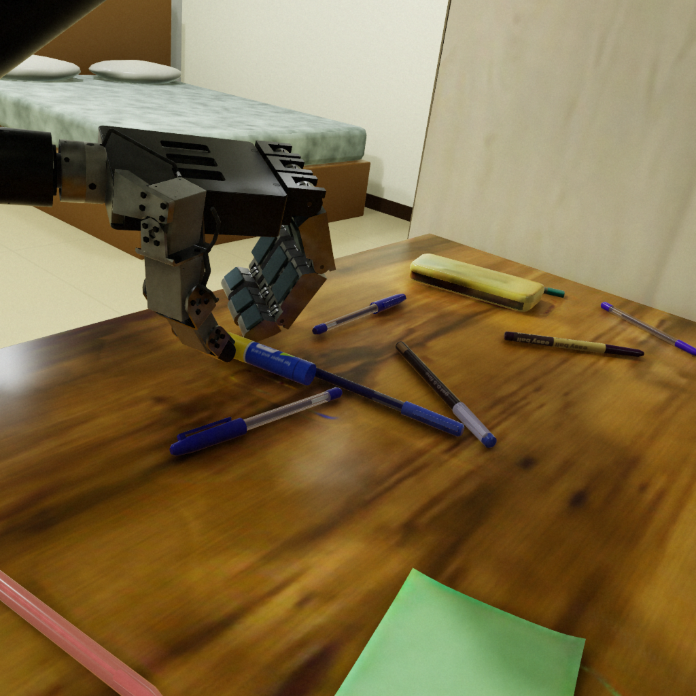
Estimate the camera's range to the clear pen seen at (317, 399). 0.499 m
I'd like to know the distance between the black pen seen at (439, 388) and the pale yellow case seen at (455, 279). 0.249 m
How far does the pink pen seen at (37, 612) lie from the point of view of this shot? 0.299 m
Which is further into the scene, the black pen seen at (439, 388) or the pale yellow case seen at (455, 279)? the pale yellow case
